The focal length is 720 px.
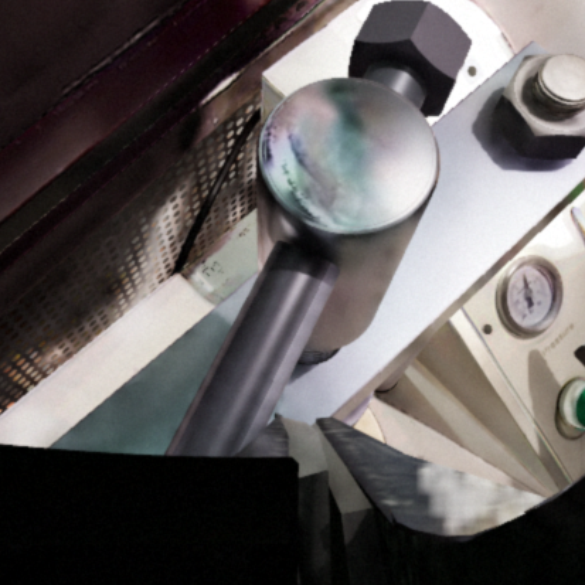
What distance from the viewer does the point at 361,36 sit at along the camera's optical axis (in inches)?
4.34

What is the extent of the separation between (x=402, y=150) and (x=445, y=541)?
0.226 feet

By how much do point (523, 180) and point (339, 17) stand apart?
0.224 meters

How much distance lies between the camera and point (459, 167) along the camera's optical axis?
7.78 inches

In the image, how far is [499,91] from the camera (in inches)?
8.15

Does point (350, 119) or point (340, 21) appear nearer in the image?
point (350, 119)

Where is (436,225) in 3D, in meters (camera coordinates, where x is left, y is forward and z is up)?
(-0.038, 0.191, 0.018)

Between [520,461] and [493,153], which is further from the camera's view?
[520,461]

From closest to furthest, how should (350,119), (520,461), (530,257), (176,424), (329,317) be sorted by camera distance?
(350,119)
(329,317)
(176,424)
(530,257)
(520,461)

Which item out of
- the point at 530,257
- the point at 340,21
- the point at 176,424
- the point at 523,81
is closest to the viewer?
the point at 176,424

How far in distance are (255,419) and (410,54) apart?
0.058 meters

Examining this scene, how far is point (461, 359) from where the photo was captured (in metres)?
0.419

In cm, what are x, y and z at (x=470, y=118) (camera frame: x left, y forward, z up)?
(-5.0, 20.3, 4.9)

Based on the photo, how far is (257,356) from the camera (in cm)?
9.3

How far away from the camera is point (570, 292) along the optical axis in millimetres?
426

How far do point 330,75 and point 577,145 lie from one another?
20.1 centimetres

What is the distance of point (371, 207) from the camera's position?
0.300ft

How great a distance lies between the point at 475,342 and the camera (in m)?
0.403

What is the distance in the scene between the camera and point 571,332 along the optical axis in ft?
1.408

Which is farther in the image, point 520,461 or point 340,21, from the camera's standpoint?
point 520,461

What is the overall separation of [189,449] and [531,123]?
139 mm

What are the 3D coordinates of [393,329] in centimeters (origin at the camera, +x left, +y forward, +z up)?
(-2.5, 18.1, -0.9)

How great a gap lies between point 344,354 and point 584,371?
305 mm
